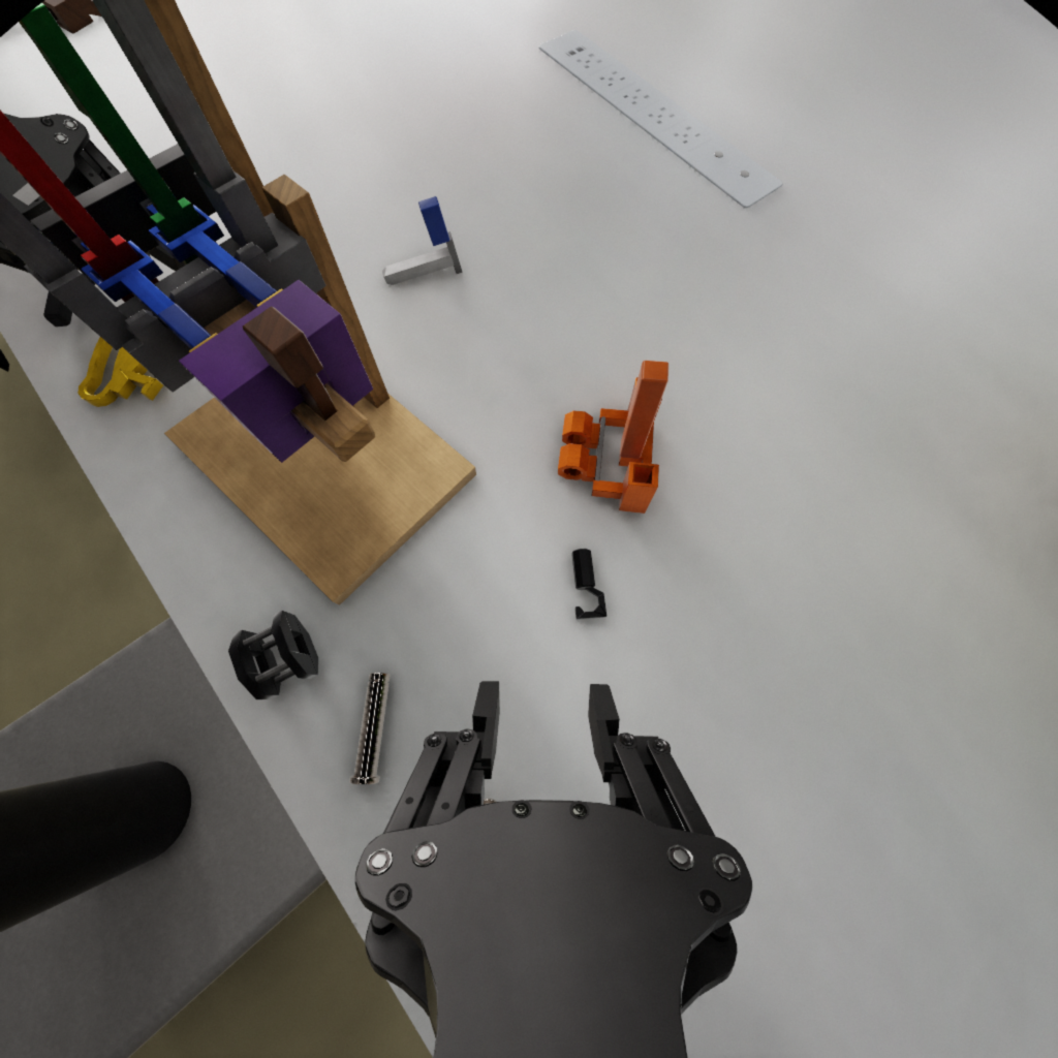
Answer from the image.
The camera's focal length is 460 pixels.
Prompt: What does the dark brown wooden bar at (270, 331) measure across (mm)? Format: JSON
Response: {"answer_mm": 13}

Prompt: I want the one farther from the camera, the small black hook at (581, 562) or the dark brown wooden bar at (270, 331). Format: JSON
Response: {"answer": "small black hook"}

Prompt: Compute the norm of the vector from the long green bar at (50, 37) to the dark brown wooden bar at (270, 331). Answer in mm. Format: JSON
Response: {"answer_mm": 102}

Prompt: how far is the orange bracket at (580, 426) from the blue bar at (232, 269) in real life
Answer in mm. Format: JSON
Response: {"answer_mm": 206}

Prompt: What's the depth to the orange bracket (mm)? Format: JSON
Response: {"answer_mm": 316}

Prompt: What's the z-distance of the blue bar at (232, 269) from the camera (mm)? Format: JSON
Response: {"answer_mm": 181}

